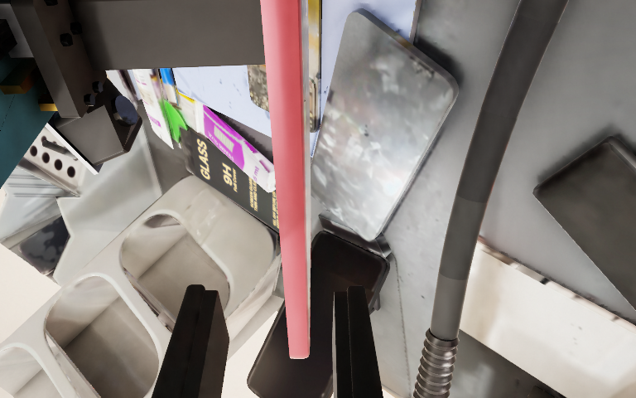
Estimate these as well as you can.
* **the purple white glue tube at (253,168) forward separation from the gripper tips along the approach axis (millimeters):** 250
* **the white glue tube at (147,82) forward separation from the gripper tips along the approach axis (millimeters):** 343
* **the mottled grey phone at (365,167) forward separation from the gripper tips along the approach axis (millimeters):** 182
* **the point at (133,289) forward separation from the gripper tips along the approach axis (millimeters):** 215
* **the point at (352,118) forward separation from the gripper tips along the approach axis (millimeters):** 191
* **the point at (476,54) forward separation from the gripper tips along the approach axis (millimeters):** 161
